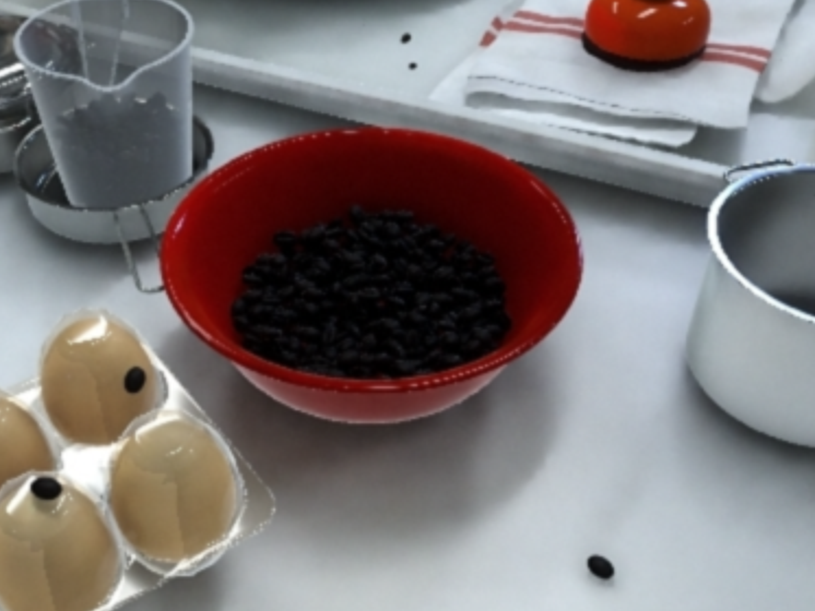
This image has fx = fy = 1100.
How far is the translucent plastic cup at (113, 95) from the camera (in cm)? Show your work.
True span ≈ 7.2 cm
Edges: (41, 121), (189, 68)
Span in pixels = √((189 − 41)² + (121 − 68)²) = 157 px
Depth = focal length × true span / span in pixels = 1100 × 7.2 / 157 = 50.4 cm
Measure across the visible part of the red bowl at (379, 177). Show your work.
True span ≈ 15.9 cm
Edges: (162, 274), (581, 274)
Span in pixels = 581 − 162 = 419 px
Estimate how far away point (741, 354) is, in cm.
40.9
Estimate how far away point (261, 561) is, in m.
0.390
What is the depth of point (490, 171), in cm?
47.1
